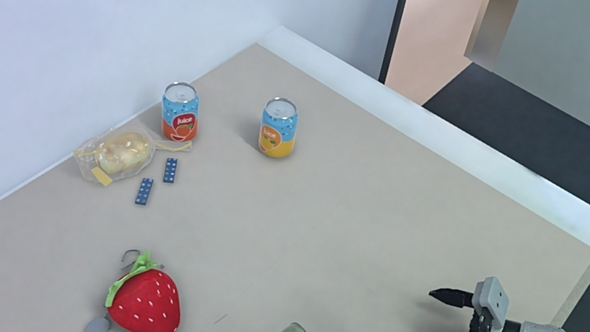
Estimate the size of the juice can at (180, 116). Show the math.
Real span ≈ 10.2 cm
Endpoints: (180, 82), (180, 141)
Span in the image = 141 − 82 = 59 px
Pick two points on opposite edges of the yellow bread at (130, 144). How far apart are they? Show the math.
Real span ≈ 7.7 cm
Endpoints: (123, 127), (141, 169)
Span in the image = √((141 − 123)² + (169 − 127)²) = 46 px
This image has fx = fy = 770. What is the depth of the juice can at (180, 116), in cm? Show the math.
Depth = focal length × real span ÷ span in the image = 770 × 10.2 ÷ 59 = 133.1 cm
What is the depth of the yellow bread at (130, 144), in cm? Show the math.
Depth = focal length × real span ÷ span in the image = 770 × 7.7 ÷ 46 = 128.9 cm
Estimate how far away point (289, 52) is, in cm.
157.4
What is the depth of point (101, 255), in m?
1.140
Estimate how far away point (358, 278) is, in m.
1.190
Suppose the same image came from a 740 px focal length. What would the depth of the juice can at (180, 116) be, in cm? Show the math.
Depth = focal length × real span ÷ span in the image = 740 × 10.2 ÷ 59 = 127.9 cm
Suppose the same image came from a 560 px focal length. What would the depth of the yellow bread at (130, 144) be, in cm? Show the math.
Depth = focal length × real span ÷ span in the image = 560 × 7.7 ÷ 46 = 93.7 cm
